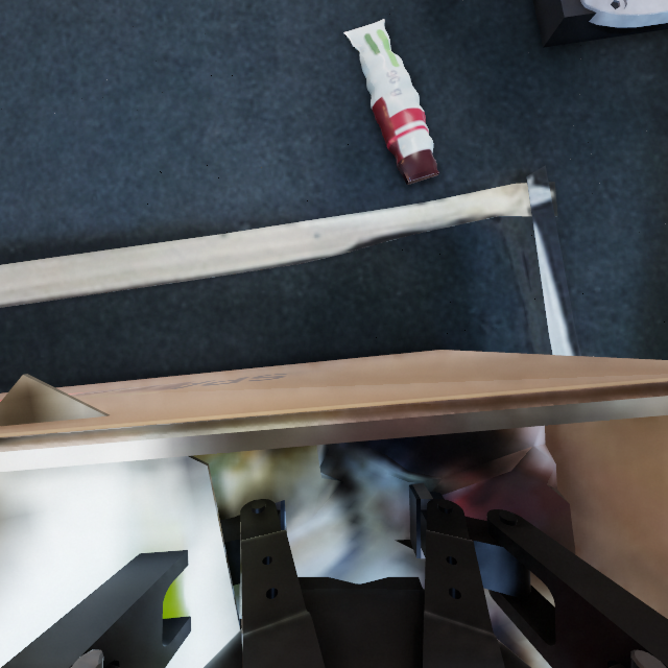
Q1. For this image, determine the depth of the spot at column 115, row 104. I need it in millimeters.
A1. 248

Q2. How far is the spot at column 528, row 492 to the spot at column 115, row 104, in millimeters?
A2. 424

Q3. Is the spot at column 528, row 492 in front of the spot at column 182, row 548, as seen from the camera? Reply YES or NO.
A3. NO

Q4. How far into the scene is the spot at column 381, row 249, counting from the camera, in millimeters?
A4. 245

